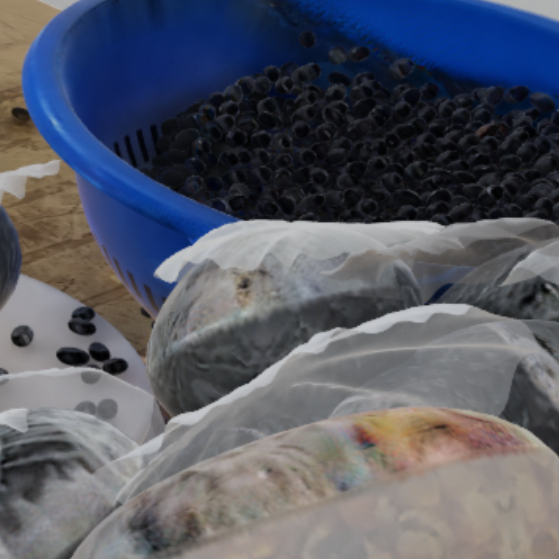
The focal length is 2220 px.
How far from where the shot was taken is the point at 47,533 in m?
0.476

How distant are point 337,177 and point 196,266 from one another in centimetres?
25.0

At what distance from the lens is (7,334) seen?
0.697 m

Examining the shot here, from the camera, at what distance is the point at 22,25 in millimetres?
1044

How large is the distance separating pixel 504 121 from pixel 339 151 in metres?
0.073

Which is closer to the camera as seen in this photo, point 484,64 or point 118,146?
point 118,146

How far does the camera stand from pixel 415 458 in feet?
1.528

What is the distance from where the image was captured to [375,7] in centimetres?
87.0

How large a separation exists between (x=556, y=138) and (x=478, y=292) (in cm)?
23.2

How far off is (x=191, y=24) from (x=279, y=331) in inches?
12.40

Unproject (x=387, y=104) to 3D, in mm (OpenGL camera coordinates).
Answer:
(42, 69, -870)

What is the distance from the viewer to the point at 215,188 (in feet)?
2.616

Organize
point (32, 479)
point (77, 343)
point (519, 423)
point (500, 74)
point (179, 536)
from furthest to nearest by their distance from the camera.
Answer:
1. point (500, 74)
2. point (77, 343)
3. point (519, 423)
4. point (32, 479)
5. point (179, 536)

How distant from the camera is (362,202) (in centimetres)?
80.4

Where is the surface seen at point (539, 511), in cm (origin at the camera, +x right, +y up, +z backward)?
(5.6, -5.0, -47.4)

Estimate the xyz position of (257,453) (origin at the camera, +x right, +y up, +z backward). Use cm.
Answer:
(-0.5, -3.7, -46.7)

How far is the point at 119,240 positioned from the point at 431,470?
0.864 ft

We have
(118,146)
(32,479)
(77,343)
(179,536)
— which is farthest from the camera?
(118,146)

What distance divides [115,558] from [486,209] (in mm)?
381

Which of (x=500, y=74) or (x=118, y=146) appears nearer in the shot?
(x=118, y=146)

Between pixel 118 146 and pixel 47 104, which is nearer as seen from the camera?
pixel 47 104

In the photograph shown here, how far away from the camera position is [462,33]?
2.850 ft

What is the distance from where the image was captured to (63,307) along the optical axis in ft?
2.361
